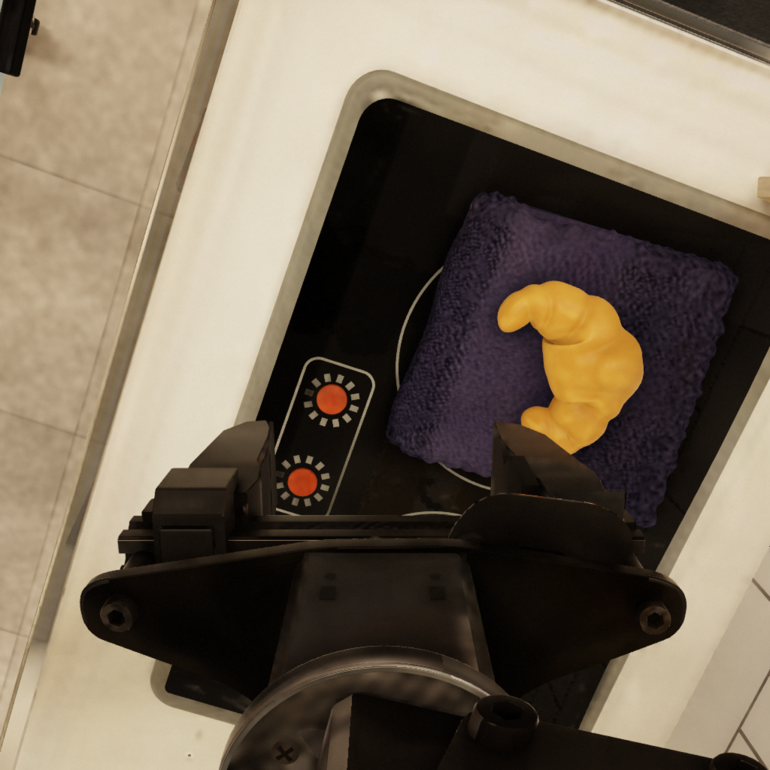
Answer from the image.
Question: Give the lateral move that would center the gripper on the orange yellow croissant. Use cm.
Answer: 6.9 to the right

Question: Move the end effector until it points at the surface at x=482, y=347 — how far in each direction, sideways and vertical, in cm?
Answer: 3.5 to the right, 1.1 up

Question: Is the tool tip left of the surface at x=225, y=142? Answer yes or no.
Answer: no

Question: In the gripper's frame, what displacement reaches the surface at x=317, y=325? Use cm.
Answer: 2.6 to the left, 1.6 up, 11.3 forward

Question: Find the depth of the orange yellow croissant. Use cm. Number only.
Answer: 27.6

